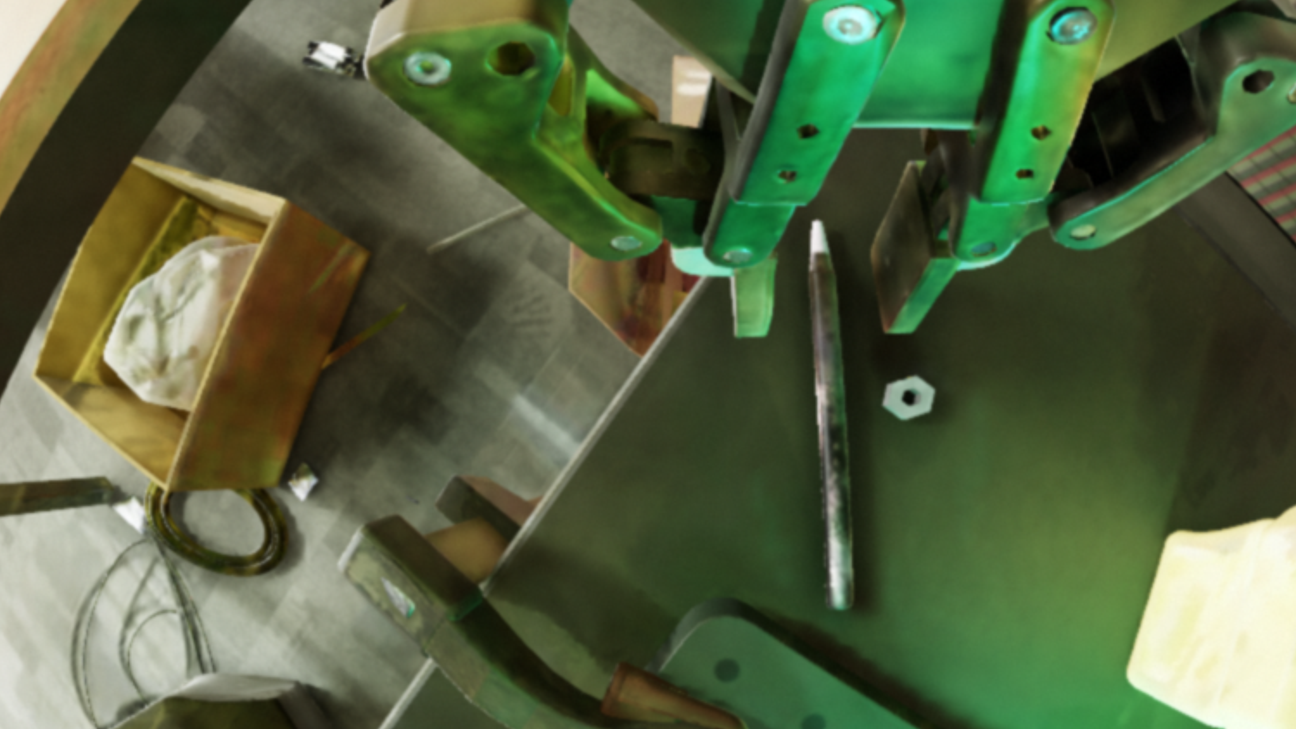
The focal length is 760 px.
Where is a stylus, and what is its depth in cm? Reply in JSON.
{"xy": [825, 334], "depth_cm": 17.7}
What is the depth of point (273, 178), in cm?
100.1
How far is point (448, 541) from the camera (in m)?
0.187
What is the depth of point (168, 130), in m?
1.019
